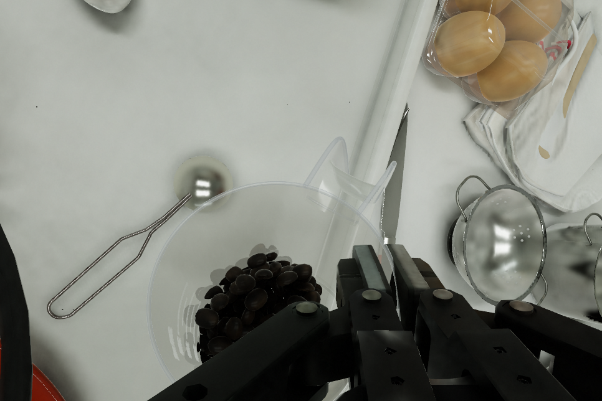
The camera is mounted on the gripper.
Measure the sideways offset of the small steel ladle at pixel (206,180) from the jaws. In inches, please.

Left: 3.4 inches.

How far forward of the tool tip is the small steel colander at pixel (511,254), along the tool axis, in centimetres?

~21.7 centimetres.

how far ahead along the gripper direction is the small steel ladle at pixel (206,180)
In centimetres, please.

~13.5 centimetres.

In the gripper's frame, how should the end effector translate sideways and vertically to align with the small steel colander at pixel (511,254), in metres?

Right: 0.166 metres; down: 0.090 metres.

